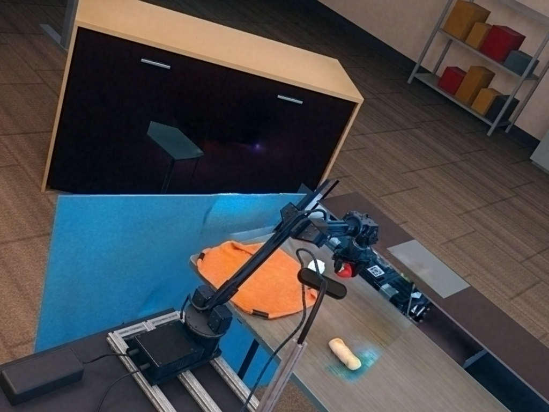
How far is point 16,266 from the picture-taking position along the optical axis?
2.40 meters

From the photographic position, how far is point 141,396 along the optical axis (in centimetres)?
123.8

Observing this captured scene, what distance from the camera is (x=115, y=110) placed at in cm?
266.3

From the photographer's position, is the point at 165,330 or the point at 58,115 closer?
the point at 165,330

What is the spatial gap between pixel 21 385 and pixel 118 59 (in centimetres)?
169.6

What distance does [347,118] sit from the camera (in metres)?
2.90

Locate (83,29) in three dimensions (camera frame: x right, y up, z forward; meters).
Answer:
(-0.743, 0.685, 2.443)

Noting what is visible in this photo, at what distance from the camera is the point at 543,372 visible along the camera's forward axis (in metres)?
1.54

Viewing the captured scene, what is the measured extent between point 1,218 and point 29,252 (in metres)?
0.23

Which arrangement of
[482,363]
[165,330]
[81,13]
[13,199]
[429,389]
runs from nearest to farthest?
[165,330]
[429,389]
[482,363]
[81,13]
[13,199]

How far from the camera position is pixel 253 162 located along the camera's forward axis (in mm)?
2940

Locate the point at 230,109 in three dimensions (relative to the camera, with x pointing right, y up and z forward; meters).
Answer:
(-0.194, 0.423, 2.759)

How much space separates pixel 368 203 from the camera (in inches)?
76.56

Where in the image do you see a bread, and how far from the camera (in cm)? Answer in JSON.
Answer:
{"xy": [340, 345], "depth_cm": 145.7}

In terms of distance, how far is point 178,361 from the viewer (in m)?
1.24

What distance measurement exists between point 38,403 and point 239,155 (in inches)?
73.86

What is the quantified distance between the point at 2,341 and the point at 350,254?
4.125ft

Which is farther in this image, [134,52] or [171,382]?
[134,52]
